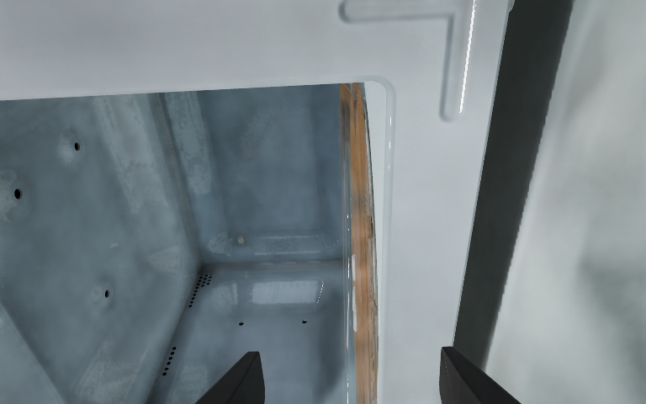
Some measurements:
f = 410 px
**Question:** The turntable plate near <361, 345> to pixel <103, 263>, how far (cm)? Round it.
**Answer:** 28 cm.

**Question:** Where along the depth axis is the turntable plate near <361, 345>, counting from the camera (cm)? Round it.
**Answer:** 12 cm.

**Question:** Pixel <555, 165> — depth (cm)? Round it.
**Answer:** 12 cm.

**Question:** Could you estimate how far pixel <103, 263> is from the camera (cm)? Round it.
**Answer:** 33 cm.

**Question:** Which is the more distant of pixel <269, 361> and pixel <604, 379>?
**Answer:** Pixel <269, 361>.

**Question:** From the camera's point of view, is pixel <37, 109> or pixel <88, 151> farther away?
**Answer:** Pixel <88, 151>.

**Question:** Not the pixel distance, the real one: how far is pixel <555, 165> from pixel <604, 379> (cm)? Round it.
**Answer:** 6 cm.

